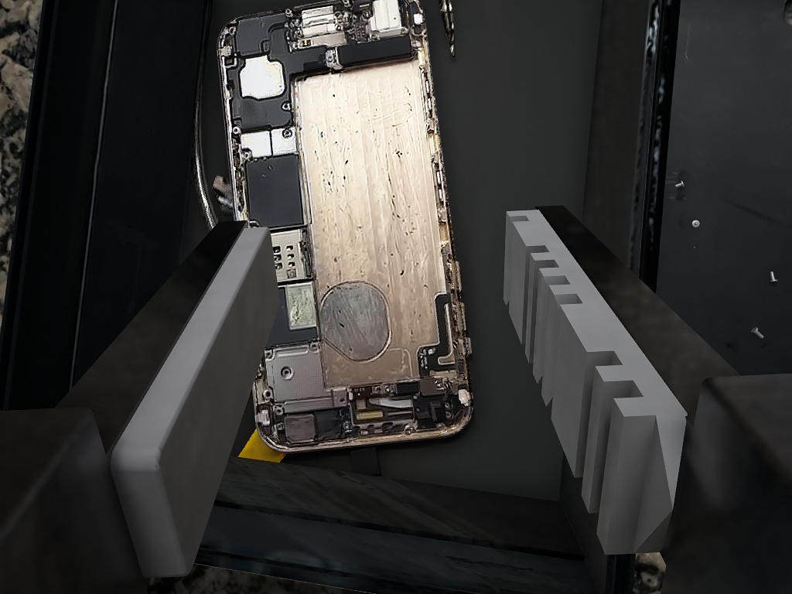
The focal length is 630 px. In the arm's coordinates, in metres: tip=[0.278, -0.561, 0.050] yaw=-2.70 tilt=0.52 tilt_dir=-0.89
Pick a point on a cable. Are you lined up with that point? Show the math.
Cable: pixel (198, 162)
Going straight down, the gripper lands at: (446, 300)
Error right in the picture ≈ -0.077 m
Error up in the picture ≈ 0.050 m
Picture right, in the arm's axes = (cos(yaw), sin(yaw)) = (cos(-2.70), sin(-2.70)) = (-0.904, -0.427)
Picture up, in the arm's axes = (-sin(yaw), cos(yaw)) = (0.427, -0.904)
Move = error right × picture right + error up × picture up = -0.077 × (-0.904, -0.427) + 0.050 × (0.427, -0.904) = (0.091, -0.012) m
Target = tip + move = (0.278, -0.561) + (0.091, -0.012) = (0.369, -0.573) m
Length of the move = √(0.091² + (-0.012)²) = 0.092 m
Lined up (within 0.02 m)? 0.092 ≥ 0.02, so no
